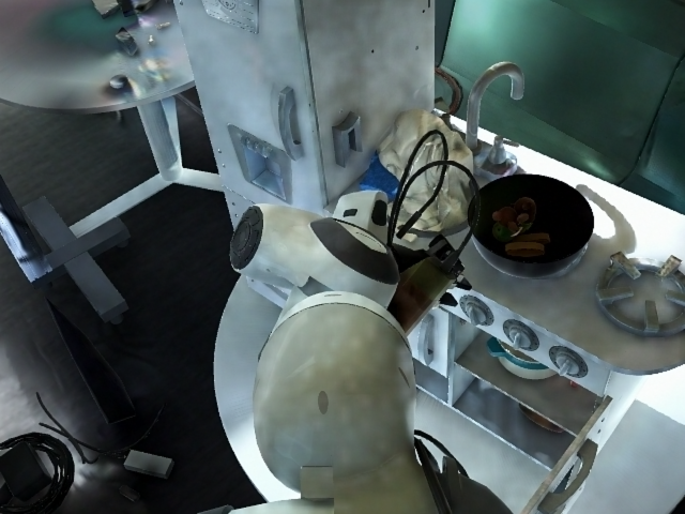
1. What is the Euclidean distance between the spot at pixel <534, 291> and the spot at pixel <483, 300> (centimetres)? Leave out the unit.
7.2
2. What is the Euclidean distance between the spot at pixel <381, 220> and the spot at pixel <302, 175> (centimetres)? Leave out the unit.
36.8
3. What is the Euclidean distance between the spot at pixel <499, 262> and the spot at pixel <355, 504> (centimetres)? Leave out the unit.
68.1
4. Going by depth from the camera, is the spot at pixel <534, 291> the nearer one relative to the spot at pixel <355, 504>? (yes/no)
no
